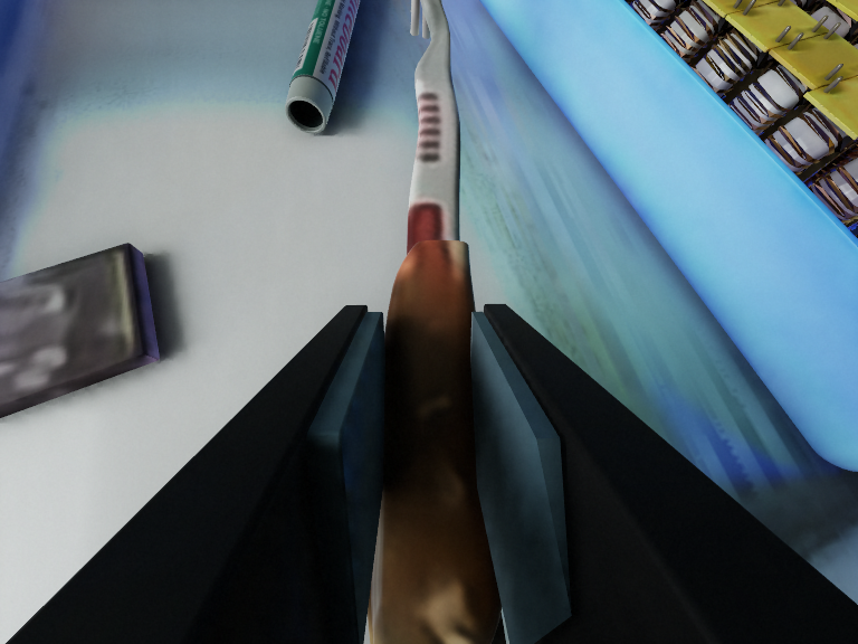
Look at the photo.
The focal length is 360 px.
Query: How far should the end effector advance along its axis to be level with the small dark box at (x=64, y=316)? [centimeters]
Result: 3.6 cm
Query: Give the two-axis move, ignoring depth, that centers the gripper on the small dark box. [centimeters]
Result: Left 10.2 cm / up 0.3 cm
